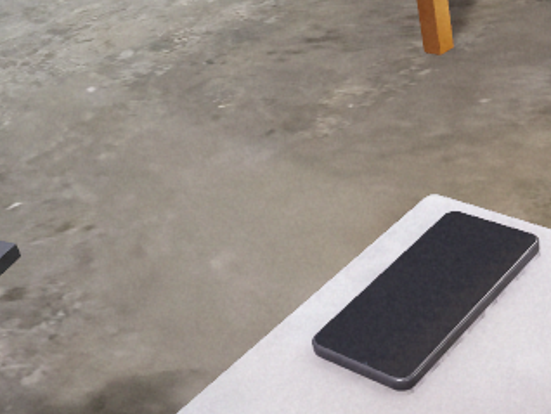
So how far away from us is the spot at (129,174) in this picture?
A) 1.83 m
B) 2.67 m
Answer: A
Which is closest to the camera between the spot at (158,38) and the black phone at pixel (395,350)?
A) the black phone at pixel (395,350)
B) the spot at (158,38)
Answer: A
camera-to-spot at (75,187) minus camera-to-spot at (409,286)?
A) 0.58 m
B) 0.40 m
C) 0.82 m
D) 1.17 m
Answer: D
Please report the distance between the lens and the spot at (510,80).
A) 3.21 m
B) 5.49 m
C) 1.88 m
Answer: C
